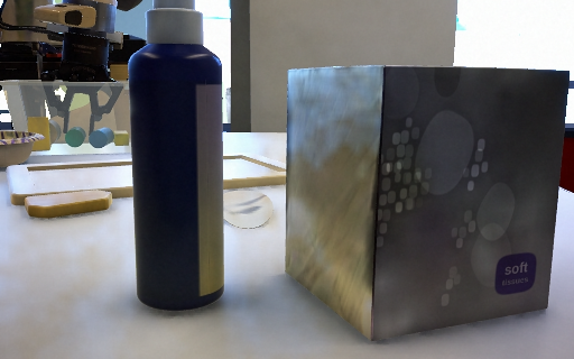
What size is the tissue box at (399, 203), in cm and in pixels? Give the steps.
Actual span ≈ 15.3 cm
Edges: (286, 201), (557, 206)
Span in the image = √((557 - 286)² + (206 - 201)²) = 271 px
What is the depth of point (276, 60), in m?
2.311
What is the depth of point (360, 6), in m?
2.287
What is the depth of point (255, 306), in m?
0.326
